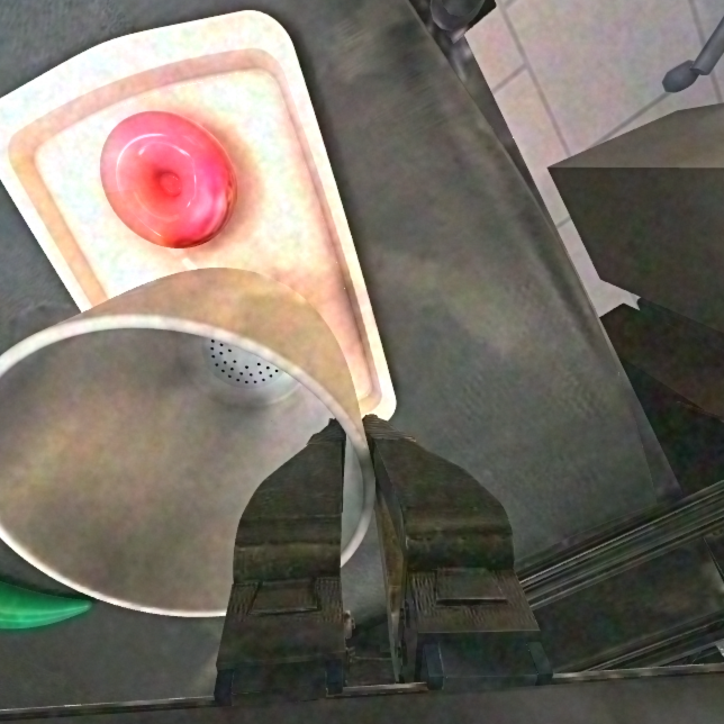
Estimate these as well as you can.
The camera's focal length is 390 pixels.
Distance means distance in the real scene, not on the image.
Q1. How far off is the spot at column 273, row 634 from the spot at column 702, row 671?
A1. approx. 6.8 centimeters

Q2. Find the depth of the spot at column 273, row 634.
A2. approx. 6.4 centimeters

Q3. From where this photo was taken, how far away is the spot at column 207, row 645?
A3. approx. 37.2 centimeters

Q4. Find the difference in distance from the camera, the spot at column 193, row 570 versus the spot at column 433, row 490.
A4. approx. 7.6 centimeters

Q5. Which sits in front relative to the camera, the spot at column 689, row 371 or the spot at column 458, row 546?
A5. the spot at column 458, row 546

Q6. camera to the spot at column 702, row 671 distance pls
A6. approx. 6.5 centimeters

